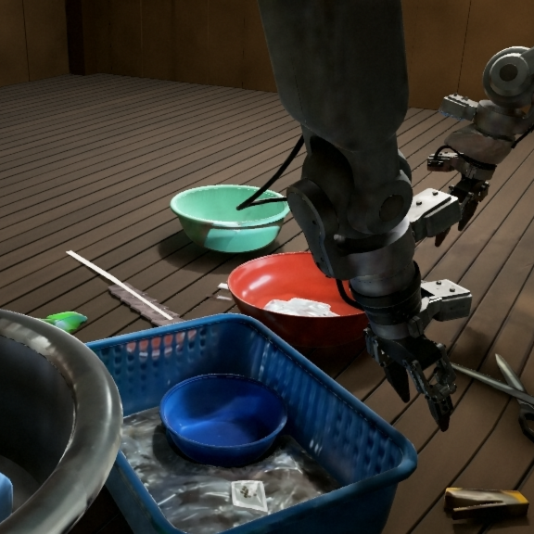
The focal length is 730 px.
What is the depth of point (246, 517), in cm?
82.8
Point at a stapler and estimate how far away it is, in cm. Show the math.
Pixel: (456, 501)
Edge pixels: (444, 503), (528, 507)
Apparent size = sqrt((528 - 444)^2 + (507 - 503)^2) = 84 px
True size: about 9.6 cm
Distance = focal length * true size / apparent size = 730 * 9.6 / 84 = 83.4 cm
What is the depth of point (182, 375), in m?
1.06
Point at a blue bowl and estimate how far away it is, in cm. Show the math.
Pixel: (205, 423)
Edge pixels: (161, 419), (287, 419)
Apparent size = 287 - 161 = 126 px
True size: about 16.4 cm
Distance = focal length * true size / apparent size = 730 * 16.4 / 126 = 95.0 cm
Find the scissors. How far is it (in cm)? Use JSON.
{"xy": [513, 378], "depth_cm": 113.3}
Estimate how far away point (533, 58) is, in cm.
108.6
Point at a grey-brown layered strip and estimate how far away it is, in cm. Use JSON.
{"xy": [138, 297], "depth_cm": 138.5}
